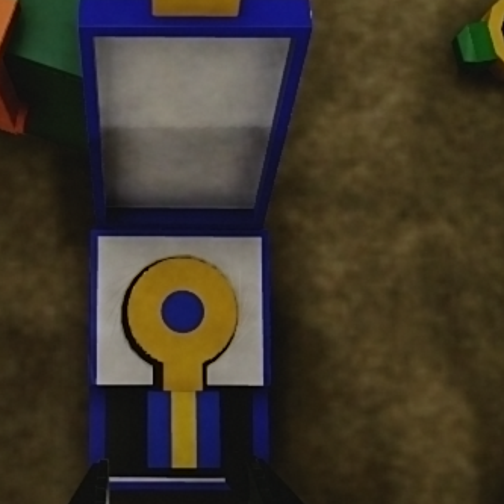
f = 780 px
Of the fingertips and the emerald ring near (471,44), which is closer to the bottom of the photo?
The fingertips.
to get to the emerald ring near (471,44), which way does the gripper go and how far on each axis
8.6cm right, then 8.2cm up, then 9.0cm forward.
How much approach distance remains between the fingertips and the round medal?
3.6cm.
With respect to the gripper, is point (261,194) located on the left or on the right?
Right.
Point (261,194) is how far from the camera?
18.8cm.
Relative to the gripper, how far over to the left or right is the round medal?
0.4cm right.
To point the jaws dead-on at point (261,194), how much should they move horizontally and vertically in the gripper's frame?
2.1cm right, then 5.2cm up.
